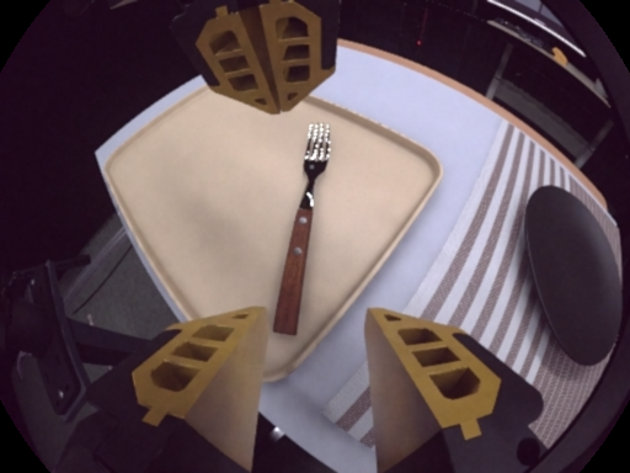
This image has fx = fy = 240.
**Question:** Which way is the black plate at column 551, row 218, left or right of the gripper jaws?
**Answer:** right

**Question:** In this picture, the fork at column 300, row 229 is left of the gripper or right?
**Answer:** left

**Question:** The surface at column 348, row 99: offset from the fingertips, in the hand frame? Round it.
**Answer:** right: 4 cm; up: 10 cm; forward: 28 cm

**Question:** What distance along the pointing axis separates the jaws from the black plate? Round it.
**Answer:** 11 cm

**Question:** Find the depth of the fork. Round it.
**Answer:** 19 cm

**Question:** Right or left: which way to slide the gripper toward the surface at column 358, row 234?
**Answer:** right

